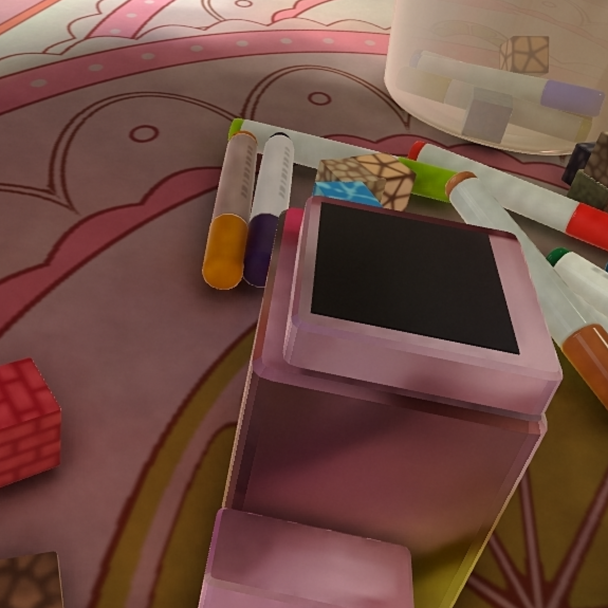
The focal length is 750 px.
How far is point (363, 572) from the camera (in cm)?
14.2
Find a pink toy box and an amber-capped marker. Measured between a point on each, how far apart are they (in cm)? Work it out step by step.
Pink toy box: pixel (402, 419), depth ~ 13.2 cm
Amber-capped marker: pixel (223, 271), depth ~ 24.7 cm
Offset in the image plane ~ 4.0 cm
Depth offset = 24.7 - 13.2 = 11.5 cm
Total distance = sqrt(offset in the image plane**2 + depth offset**2) = sqrt(4.0**2 + 11.5**2) = 12.2 cm
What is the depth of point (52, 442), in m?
0.179
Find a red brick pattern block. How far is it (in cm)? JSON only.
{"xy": [10, 445], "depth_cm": 17.1}
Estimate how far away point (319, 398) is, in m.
0.133
